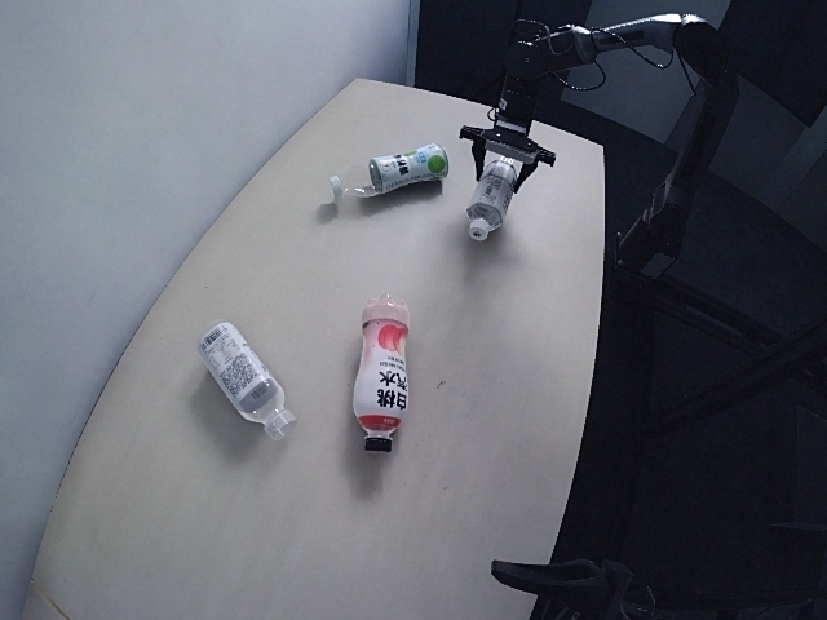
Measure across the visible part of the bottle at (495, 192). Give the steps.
Physical size ≈ 6.3 cm
Edge pixels: (476, 185), (511, 198)
Size in the image = √((511 - 476)² + (198 - 185)²) = 37 px
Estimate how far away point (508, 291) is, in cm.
58.0
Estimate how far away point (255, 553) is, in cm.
37.0
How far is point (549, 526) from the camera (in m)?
0.41
